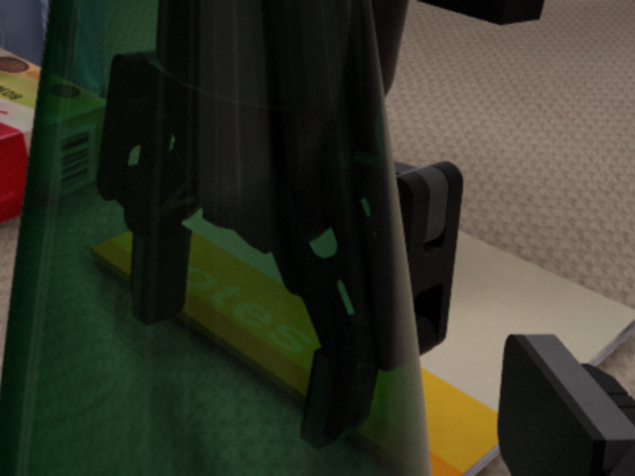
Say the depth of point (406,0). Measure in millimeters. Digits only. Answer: 264
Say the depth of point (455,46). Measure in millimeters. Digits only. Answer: 725
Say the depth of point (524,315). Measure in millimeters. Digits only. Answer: 406
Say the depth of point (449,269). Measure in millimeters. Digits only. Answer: 269
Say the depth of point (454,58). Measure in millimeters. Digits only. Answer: 702
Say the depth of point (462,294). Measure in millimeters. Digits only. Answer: 418
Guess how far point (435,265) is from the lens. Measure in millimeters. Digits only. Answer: 263
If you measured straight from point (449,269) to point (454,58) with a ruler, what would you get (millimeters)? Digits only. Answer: 462
